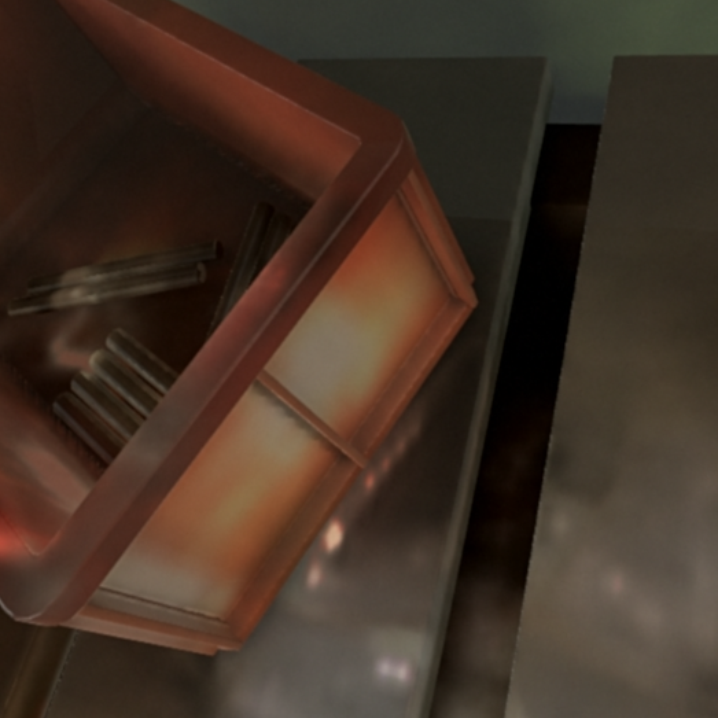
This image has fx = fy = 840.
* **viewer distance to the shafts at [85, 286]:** 51 centimeters
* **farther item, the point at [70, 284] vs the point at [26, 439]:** The point at [70, 284]
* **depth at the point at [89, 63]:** 52 centimeters
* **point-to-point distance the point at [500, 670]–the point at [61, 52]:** 44 centimeters
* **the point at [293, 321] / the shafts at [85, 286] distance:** 25 centimeters
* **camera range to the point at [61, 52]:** 50 centimeters
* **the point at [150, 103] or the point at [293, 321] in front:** The point at [293, 321]
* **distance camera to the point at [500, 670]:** 50 centimeters
